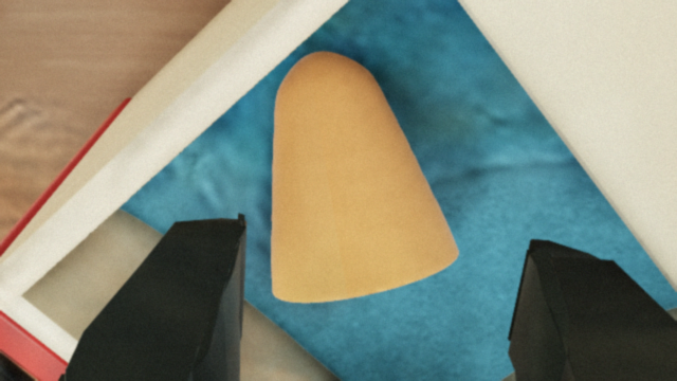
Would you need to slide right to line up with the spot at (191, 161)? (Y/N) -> N
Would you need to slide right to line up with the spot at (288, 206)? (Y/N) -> N
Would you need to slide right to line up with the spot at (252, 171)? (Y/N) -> N
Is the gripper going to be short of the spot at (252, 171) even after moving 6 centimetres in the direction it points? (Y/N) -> N
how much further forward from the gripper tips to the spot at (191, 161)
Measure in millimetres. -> 36
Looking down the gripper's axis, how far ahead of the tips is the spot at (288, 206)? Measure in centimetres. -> 1.5
